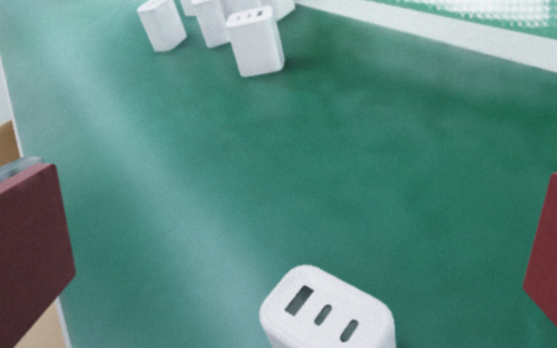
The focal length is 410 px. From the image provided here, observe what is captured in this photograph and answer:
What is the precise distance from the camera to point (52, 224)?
7.0 cm

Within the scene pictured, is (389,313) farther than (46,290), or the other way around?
(389,313)

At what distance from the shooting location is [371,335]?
128 mm

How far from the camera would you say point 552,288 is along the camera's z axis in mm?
68

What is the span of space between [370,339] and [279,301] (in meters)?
0.03

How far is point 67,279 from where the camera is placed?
0.07 metres

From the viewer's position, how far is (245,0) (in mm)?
443

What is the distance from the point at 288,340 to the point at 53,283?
0.08 metres

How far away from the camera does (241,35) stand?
0.36m

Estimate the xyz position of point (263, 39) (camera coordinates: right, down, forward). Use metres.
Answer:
(-0.014, -0.121, 0.364)

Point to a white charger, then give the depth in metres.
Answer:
(159,11), 0.462 metres

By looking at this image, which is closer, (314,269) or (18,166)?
(18,166)

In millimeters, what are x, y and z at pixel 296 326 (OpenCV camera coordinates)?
(6, 51, 136)

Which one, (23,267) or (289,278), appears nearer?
(23,267)

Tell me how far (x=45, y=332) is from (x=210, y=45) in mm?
327

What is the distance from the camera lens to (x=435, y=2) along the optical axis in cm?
42.1

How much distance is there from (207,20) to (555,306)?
1.441 feet

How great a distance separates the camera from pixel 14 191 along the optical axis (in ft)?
0.20
